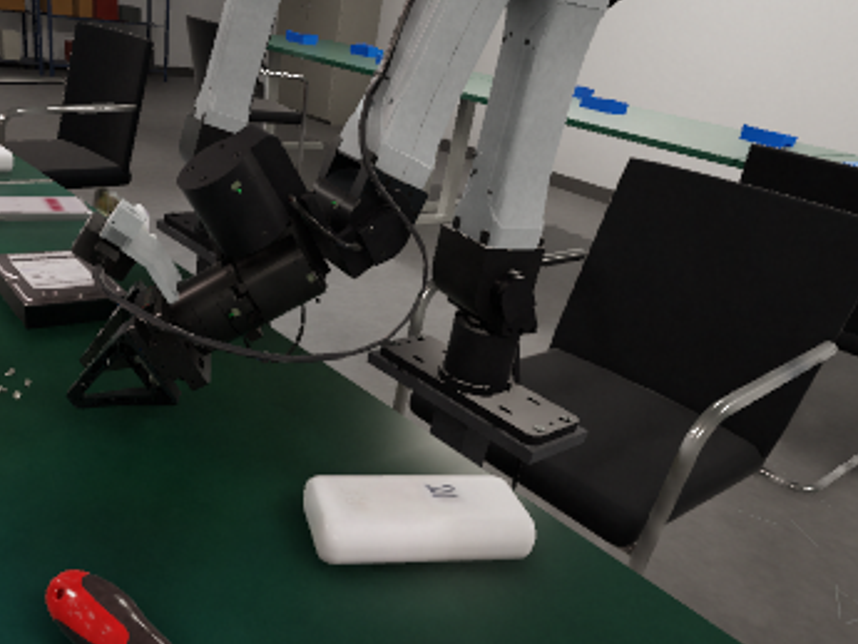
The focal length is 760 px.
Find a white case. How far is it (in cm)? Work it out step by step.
Position in the image: (374, 510)
Edge pixels: (305, 519), (532, 519)
Apparent size = 532 − 305 = 227 px
Actual size ≈ 14.9 cm
Depth = focal length × actual size / apparent size = 760 × 14.9 / 227 = 49.9 cm
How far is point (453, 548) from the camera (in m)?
0.48
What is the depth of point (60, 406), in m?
0.60
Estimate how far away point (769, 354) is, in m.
1.30
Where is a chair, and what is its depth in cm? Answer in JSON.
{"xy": [662, 294], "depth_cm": 144.6}
